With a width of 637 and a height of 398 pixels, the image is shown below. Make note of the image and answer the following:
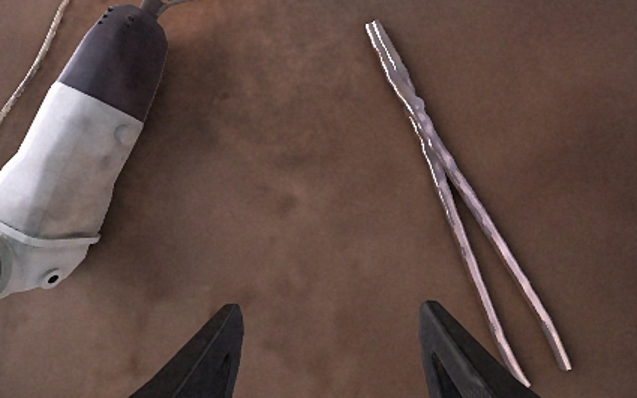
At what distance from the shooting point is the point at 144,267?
0.272m

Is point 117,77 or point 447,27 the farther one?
point 447,27

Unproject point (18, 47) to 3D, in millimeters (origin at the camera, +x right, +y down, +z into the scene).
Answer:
(-315, -159, 300)

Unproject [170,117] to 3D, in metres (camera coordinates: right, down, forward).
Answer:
(-0.148, -0.081, 0.283)

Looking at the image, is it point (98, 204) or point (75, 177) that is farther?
point (98, 204)

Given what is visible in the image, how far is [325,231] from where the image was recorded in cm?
26.4

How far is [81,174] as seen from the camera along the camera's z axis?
231 mm

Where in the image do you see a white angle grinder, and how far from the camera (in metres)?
(72, 198), 0.229 metres

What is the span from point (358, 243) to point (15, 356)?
354 millimetres

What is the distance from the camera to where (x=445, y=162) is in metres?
0.253

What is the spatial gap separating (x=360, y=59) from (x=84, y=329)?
376mm

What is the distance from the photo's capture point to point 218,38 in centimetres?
28.6

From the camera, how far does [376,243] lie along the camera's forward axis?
26.0 cm

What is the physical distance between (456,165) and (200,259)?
259 millimetres

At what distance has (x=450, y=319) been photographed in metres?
0.082

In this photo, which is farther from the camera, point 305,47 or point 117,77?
point 305,47

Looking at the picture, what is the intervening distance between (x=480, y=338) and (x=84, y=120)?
1.248 feet

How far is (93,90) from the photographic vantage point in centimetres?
22.6
